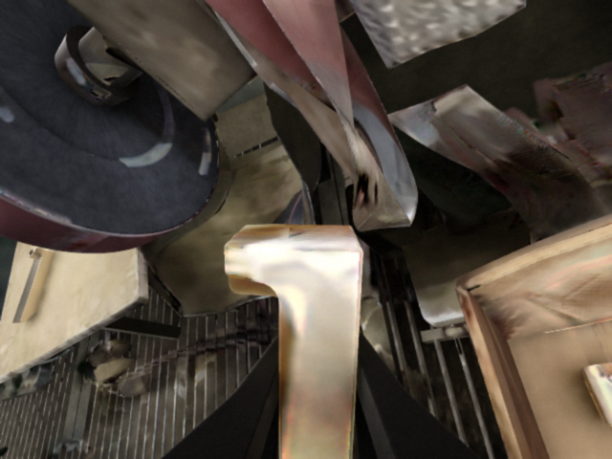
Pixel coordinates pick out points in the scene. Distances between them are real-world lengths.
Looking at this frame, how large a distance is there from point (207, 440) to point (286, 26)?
0.163 metres

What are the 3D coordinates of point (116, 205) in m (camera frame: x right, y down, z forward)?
(-0.162, -0.021, 0.308)

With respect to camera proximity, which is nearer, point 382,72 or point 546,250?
point 546,250

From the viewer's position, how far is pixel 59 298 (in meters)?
0.578

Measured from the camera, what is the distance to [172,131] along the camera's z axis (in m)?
0.402

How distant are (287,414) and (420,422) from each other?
0.037 m

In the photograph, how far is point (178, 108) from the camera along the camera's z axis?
42.3 centimetres

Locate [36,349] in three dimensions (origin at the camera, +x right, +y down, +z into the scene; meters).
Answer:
(-0.416, 0.185, 0.558)

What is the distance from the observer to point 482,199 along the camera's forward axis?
54.7 centimetres

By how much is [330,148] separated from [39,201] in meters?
0.217

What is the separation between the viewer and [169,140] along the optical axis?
1.292ft

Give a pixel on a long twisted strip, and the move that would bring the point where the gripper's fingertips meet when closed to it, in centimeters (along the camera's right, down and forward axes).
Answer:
(335, 80), offset (1.2, -11.5, 8.0)

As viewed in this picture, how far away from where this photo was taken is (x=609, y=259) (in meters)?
0.178

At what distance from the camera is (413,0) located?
18.3 centimetres

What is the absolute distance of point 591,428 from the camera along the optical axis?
8.73 inches

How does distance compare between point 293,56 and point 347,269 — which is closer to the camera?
point 347,269

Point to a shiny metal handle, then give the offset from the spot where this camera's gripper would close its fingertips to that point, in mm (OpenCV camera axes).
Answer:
(325, 375), offset (1, -3, -26)

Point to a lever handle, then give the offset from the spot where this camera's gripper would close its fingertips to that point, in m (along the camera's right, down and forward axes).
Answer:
[23,309], offset (-0.463, 0.093, 0.476)

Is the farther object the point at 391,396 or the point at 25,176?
the point at 25,176

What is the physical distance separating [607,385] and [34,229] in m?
0.384
